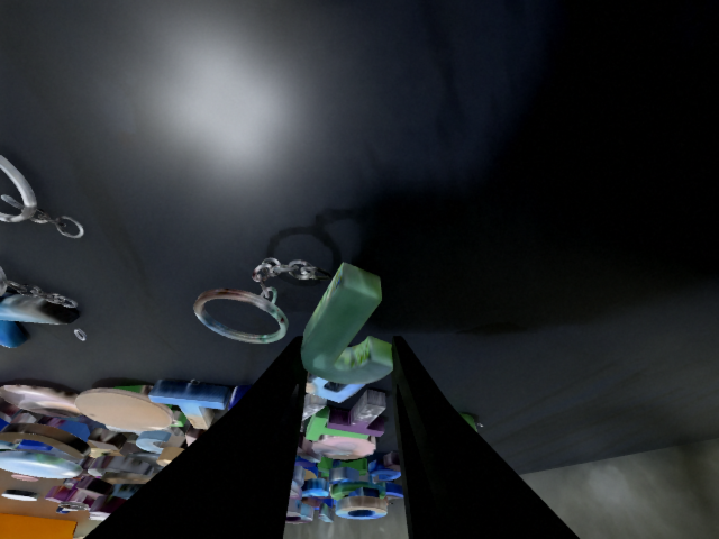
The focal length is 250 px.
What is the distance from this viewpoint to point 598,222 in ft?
0.290

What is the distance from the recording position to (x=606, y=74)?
0.064 metres

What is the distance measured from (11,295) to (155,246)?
7.8cm

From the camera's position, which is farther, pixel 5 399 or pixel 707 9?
pixel 5 399

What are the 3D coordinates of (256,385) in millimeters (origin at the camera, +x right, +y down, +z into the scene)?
(-25, 28, 61)

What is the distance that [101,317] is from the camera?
122 mm

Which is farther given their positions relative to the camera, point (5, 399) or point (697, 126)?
point (5, 399)

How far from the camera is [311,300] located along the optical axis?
113mm

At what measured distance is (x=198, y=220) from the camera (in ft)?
0.294

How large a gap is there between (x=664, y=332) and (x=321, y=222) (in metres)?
0.174

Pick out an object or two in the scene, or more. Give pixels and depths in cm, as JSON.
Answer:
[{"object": "green letter keyring", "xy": [320, 352], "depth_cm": 8.0}, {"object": "beige oval disc", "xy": [135, 409], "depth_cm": 16.1}, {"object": "pale blue disc charm", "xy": [7, 458], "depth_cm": 18.6}]

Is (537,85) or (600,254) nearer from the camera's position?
(537,85)

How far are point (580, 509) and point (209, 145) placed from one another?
387 mm

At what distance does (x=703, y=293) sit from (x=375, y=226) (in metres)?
0.145

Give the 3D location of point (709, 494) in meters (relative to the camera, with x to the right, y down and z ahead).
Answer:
(0.268, 0.173, 0.194)

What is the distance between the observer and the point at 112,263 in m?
0.102

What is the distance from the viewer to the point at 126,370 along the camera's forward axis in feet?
0.494

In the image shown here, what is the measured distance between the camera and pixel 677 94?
6.6 centimetres
